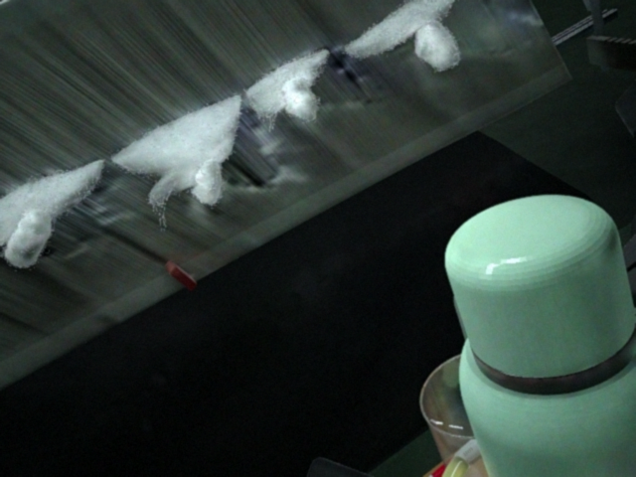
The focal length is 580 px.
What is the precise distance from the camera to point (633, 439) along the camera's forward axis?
0.202 meters

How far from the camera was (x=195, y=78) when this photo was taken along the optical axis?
47.5 centimetres

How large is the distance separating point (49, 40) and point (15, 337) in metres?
0.235

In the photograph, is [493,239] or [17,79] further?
[17,79]

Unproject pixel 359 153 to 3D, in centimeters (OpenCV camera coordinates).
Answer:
(3.9, -8.1, 54.9)

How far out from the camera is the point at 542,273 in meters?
0.189

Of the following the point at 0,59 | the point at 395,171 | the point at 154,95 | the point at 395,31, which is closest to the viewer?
the point at 0,59

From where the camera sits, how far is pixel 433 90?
1.839 feet

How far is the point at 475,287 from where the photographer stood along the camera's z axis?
0.203 m

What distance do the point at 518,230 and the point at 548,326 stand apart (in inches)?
1.42

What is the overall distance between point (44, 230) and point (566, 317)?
0.372 metres

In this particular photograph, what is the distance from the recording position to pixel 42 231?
0.428 meters

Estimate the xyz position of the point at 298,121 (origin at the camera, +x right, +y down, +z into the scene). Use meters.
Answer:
(-0.017, -0.104, 0.517)

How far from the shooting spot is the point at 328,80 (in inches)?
20.35

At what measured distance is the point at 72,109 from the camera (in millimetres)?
446

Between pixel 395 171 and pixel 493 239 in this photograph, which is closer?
pixel 493 239

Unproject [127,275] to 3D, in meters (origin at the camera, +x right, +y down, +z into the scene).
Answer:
(-0.162, 0.032, 0.494)

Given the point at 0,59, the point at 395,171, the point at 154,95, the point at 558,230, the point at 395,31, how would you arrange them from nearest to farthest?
the point at 558,230 < the point at 0,59 < the point at 154,95 < the point at 395,31 < the point at 395,171

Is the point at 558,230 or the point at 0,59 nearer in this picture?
the point at 558,230

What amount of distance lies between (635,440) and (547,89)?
489 mm

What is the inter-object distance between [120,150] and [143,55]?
3.05 inches

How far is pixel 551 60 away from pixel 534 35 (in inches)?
1.42

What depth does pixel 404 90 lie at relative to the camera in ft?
1.800
